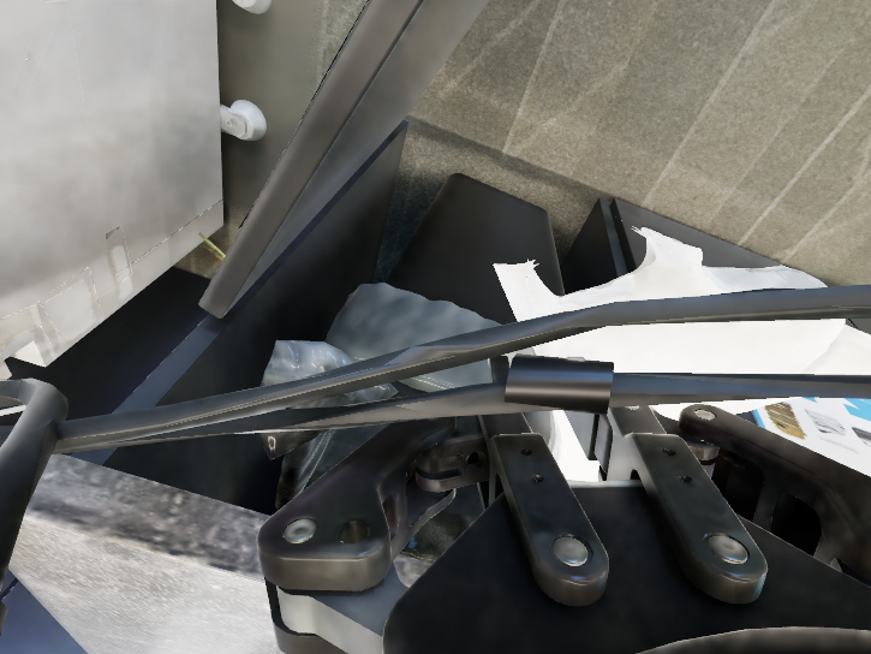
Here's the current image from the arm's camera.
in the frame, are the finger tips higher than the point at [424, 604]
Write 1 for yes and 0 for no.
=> 1
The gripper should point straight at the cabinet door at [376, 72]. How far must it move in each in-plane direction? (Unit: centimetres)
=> left by 7.1 centimeters, up by 12.6 centimeters
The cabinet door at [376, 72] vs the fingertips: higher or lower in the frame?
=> higher
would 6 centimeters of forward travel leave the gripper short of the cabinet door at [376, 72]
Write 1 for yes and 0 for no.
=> 1
